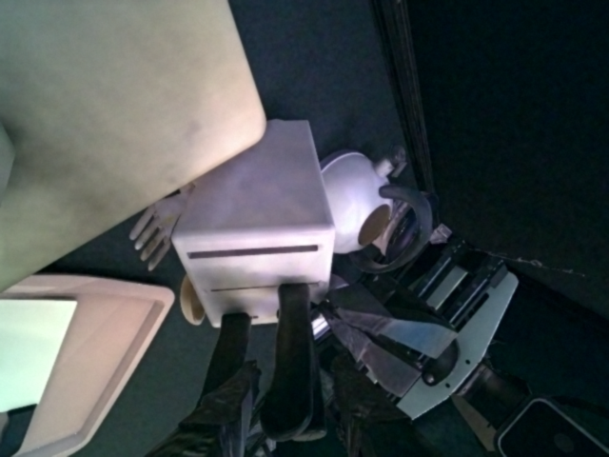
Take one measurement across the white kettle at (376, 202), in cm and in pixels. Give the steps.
Physical size ~ 12.0 cm
Opposite edges: (370, 160), (388, 271)
Size in pixels = sqrt((388 - 370)**2 + (271 - 160)**2) = 112 px
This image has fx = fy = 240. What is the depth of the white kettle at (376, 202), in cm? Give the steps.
Depth = focal length * physical size / size in pixels = 240 * 12.0 / 112 = 25.7 cm
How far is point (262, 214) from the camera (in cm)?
10.2
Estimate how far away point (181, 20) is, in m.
0.056
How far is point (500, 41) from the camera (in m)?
0.185
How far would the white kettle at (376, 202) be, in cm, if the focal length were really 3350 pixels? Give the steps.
Depth = focal length * physical size / size in pixels = 3350 * 12.0 / 112 = 358.9 cm
